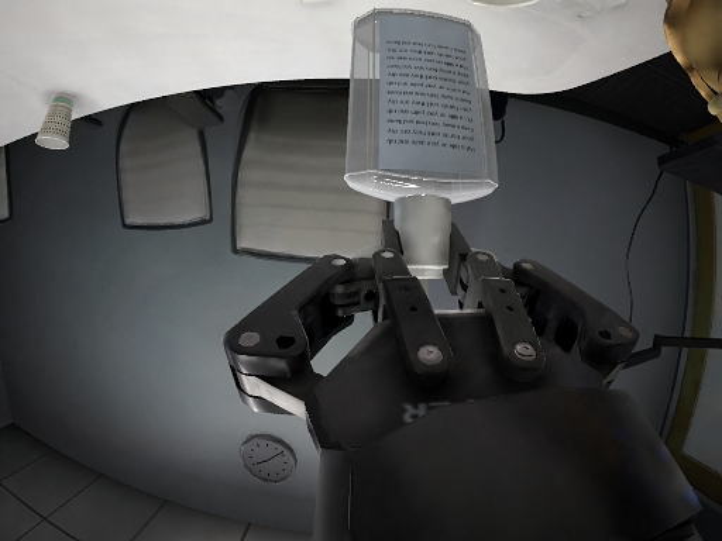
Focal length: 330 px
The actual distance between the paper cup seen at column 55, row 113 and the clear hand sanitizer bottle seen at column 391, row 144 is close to 78.5cm.
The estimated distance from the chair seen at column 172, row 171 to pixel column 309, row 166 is 53.1cm.
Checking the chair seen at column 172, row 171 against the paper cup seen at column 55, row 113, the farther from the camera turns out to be the chair.
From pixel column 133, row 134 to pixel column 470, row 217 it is 154.9cm.
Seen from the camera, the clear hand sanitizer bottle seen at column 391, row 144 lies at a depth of 13.6cm.
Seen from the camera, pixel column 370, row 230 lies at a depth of 103.3cm.
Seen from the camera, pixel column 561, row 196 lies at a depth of 153.8cm.
